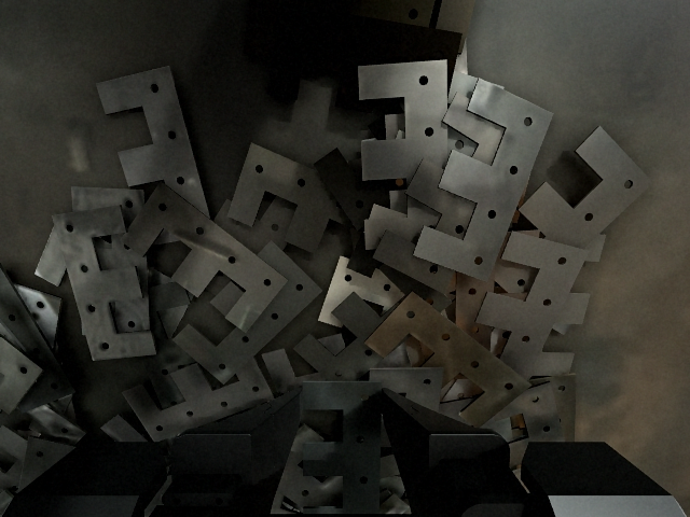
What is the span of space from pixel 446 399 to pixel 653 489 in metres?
0.123

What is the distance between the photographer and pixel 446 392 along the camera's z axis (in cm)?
18.7

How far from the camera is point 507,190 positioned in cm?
14.8

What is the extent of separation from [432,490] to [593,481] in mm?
48

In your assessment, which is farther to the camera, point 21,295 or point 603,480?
point 21,295

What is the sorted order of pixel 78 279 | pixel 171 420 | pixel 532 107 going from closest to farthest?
1. pixel 532 107
2. pixel 78 279
3. pixel 171 420

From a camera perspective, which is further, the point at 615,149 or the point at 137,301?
the point at 137,301

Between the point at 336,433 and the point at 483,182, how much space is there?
18.0cm

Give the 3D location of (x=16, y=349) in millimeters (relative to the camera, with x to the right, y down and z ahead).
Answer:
(-223, 62, 176)

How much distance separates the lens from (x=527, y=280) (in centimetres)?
16.7

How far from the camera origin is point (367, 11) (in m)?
0.144

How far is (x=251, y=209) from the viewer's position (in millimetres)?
167

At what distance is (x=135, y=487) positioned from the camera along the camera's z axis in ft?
0.234

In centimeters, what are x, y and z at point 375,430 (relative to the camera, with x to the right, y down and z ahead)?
(1.9, 10.7, 16.1)

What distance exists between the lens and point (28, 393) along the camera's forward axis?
186mm

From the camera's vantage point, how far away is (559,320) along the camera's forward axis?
0.177 meters
